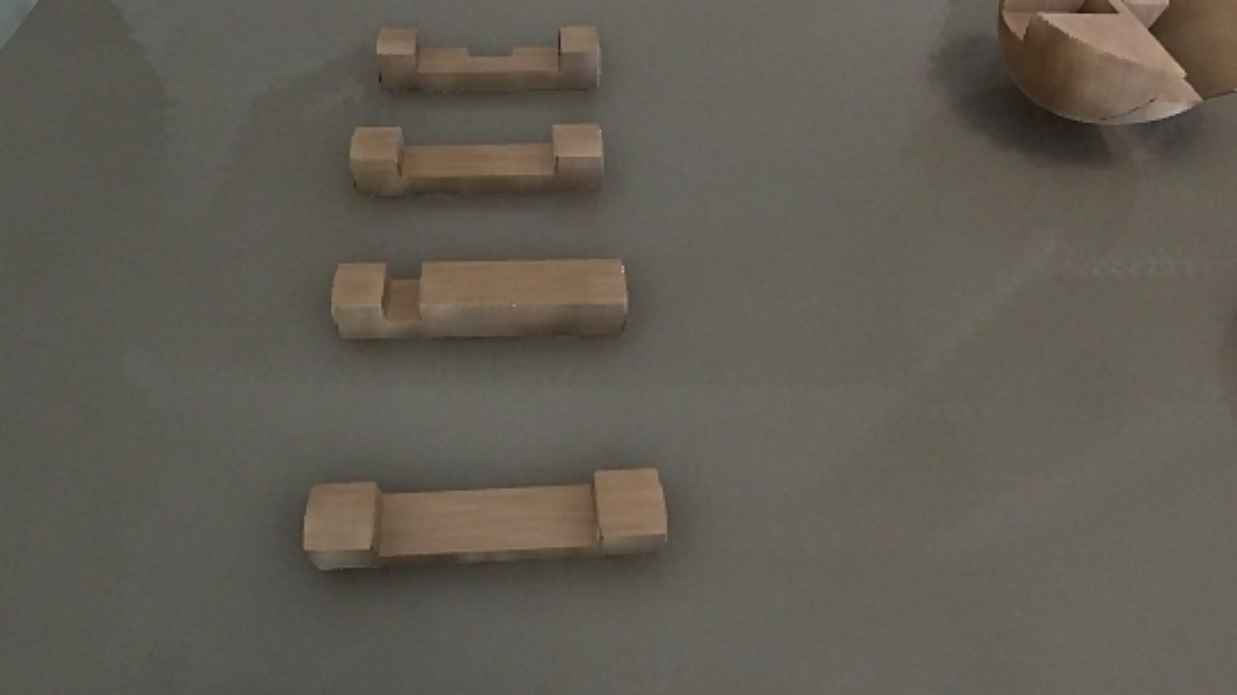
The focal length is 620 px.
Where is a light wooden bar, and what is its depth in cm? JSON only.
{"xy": [529, 307], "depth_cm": 11.8}
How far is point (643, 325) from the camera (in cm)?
12.8
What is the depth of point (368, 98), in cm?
16.4
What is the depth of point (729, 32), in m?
0.178
